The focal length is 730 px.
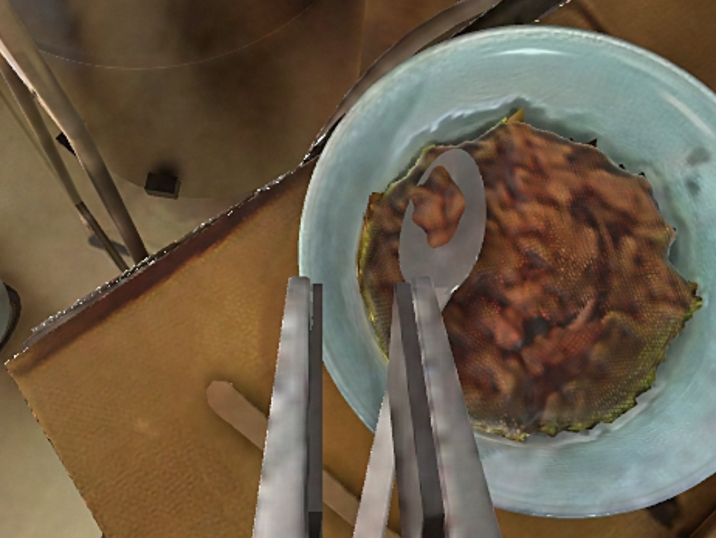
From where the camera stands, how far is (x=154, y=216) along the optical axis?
1.170 meters

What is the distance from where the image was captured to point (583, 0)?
33.4cm

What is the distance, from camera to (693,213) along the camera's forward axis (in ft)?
0.957

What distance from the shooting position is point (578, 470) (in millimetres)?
254

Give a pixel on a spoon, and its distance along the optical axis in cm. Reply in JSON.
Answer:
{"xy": [447, 275], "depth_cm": 27.5}

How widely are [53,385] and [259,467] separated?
0.092 metres

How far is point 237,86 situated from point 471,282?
19.74 inches

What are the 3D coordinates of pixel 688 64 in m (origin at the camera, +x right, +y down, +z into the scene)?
(0.146, -0.091, 0.331)

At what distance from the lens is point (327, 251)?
0.854ft

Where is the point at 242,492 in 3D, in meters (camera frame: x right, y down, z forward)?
(-0.047, 0.088, 0.287)

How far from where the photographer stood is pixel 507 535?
11.37 inches

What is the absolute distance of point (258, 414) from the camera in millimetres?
286

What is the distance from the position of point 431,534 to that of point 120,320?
0.746ft

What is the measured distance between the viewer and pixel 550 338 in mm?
280

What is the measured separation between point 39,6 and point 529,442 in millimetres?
511
